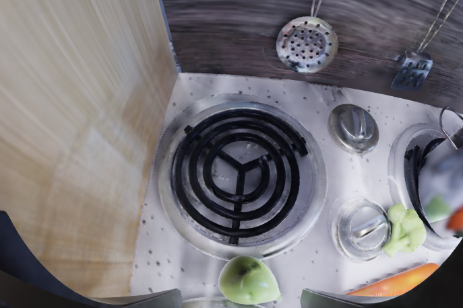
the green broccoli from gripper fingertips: 12.9 centimetres.
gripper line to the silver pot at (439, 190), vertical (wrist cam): 4.5 centimetres up.
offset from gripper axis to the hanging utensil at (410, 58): 14.9 centimetres right, then 14.4 centimetres up.
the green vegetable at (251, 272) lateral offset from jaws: 0.6 centimetres right.
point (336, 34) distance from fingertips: 20.6 centimetres.
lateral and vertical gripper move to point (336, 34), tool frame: 8.1 centimetres right, then 15.6 centimetres up.
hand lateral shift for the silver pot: 14.7 centimetres right.
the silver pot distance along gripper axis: 3.1 centimetres.
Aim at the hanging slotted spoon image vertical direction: Up.
